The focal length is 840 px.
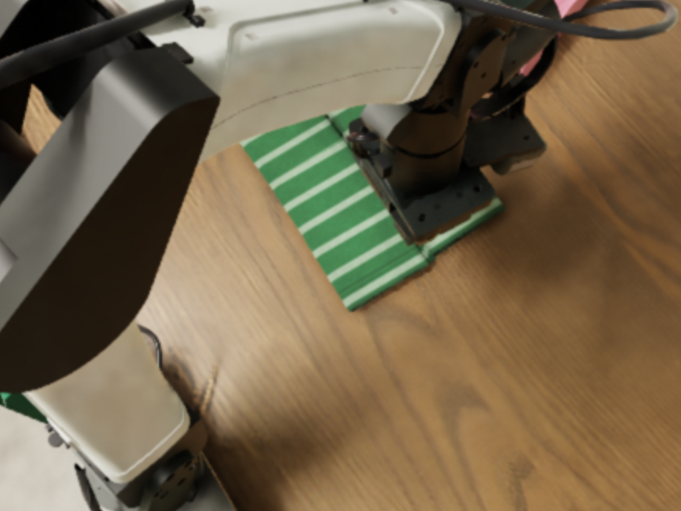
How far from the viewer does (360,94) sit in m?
0.380

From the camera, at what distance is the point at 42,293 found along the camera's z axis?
0.864ft

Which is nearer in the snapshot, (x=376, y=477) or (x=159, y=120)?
(x=159, y=120)

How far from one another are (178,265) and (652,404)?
1.359 ft

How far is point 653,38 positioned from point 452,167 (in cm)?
35.8

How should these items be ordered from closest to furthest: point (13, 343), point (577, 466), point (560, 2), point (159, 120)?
point (159, 120) < point (13, 343) < point (577, 466) < point (560, 2)

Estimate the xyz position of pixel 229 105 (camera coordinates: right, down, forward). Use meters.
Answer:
(-0.039, -0.053, 0.296)

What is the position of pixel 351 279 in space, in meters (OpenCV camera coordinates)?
(0.010, 0.020, 0.711)

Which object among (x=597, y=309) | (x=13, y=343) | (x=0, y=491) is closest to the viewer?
(x=13, y=343)

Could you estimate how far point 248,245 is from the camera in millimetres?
739

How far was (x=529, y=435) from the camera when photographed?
26.18 inches

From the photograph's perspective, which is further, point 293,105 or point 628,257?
point 628,257

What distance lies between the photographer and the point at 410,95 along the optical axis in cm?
40.6

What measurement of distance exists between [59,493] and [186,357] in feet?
2.734

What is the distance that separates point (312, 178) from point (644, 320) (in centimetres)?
31.2

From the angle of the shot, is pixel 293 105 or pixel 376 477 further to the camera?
pixel 376 477

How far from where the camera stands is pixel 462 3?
0.382 meters

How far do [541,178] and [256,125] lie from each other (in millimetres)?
464

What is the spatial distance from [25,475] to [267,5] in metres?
1.295

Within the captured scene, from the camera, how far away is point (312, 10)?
0.329 m

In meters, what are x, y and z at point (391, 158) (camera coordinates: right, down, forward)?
(0.034, -0.064, 0.545)

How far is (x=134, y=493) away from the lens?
1.683ft

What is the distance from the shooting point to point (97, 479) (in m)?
0.564
